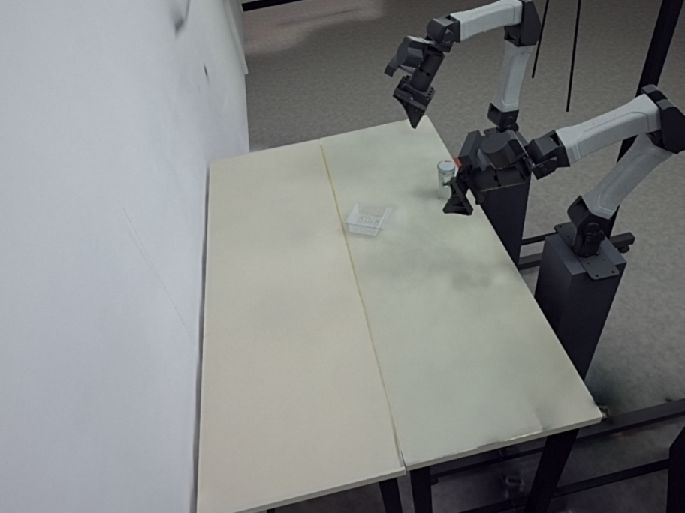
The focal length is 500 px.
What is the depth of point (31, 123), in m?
0.72
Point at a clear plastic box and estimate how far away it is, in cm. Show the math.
Location: (358, 219)
Endpoints: (348, 215), (386, 221)
Size in the image = √((386 - 348)² + (221 - 215)²) = 38 px
Real size ≈ 11.6 cm
Depth = focal length × real size / size in the image = 500 × 11.6 / 38 = 152.6 cm
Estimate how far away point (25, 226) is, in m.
0.66
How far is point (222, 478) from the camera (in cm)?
100.2
